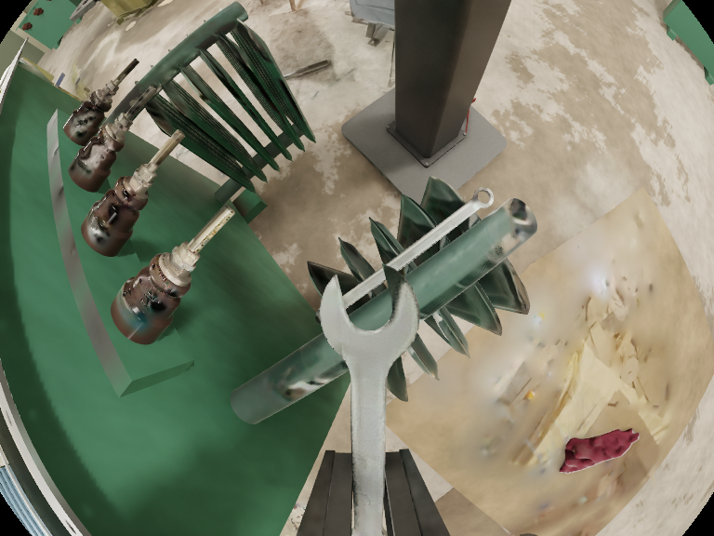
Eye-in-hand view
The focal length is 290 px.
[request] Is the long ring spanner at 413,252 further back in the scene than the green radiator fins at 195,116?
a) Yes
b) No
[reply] b
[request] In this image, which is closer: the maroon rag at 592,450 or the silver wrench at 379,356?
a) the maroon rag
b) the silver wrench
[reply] b
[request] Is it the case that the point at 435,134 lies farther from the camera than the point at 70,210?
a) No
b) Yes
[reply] b
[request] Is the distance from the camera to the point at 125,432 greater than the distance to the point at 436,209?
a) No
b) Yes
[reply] a
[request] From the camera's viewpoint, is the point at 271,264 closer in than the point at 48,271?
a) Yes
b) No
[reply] b
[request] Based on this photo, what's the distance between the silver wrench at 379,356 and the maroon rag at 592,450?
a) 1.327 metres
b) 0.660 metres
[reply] a
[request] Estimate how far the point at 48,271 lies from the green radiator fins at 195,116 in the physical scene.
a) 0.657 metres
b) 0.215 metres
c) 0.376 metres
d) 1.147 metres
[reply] c
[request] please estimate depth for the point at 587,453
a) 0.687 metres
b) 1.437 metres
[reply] a
